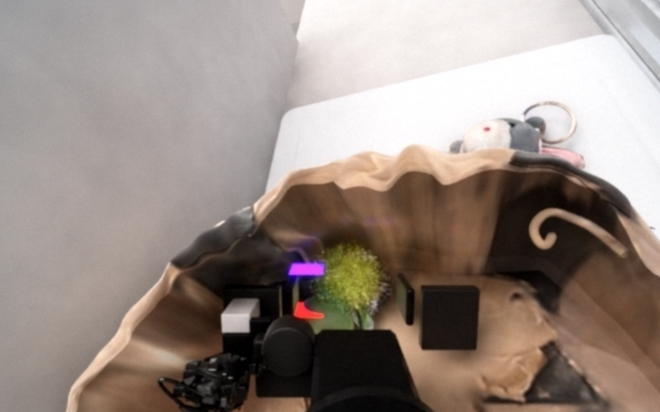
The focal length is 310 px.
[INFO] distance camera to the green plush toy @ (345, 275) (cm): 17.1
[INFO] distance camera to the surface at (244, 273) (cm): 16.8
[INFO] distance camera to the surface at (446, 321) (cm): 14.1
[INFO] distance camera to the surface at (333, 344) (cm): 10.1
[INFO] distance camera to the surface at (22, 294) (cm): 12.0
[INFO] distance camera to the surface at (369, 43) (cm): 38.4
